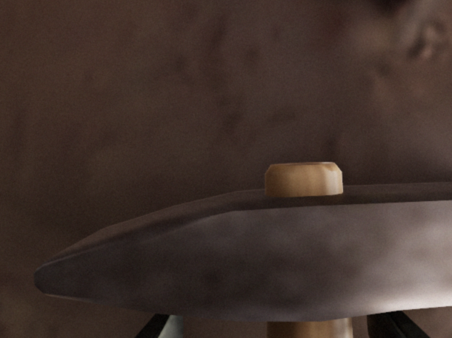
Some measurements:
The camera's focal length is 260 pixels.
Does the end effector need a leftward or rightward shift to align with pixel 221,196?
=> Left.
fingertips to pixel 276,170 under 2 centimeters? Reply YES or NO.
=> NO.
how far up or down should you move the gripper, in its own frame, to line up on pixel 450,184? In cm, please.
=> Up: 4.2 centimeters.
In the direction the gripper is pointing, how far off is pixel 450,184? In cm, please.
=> 1.5 centimeters.
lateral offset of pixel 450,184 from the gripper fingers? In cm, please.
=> Right: 6.1 centimeters.
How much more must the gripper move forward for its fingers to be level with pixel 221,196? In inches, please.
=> 0.5 inches.
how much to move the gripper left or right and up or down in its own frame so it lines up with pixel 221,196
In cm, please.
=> Left: 1.8 centimeters, then up: 3.9 centimeters.
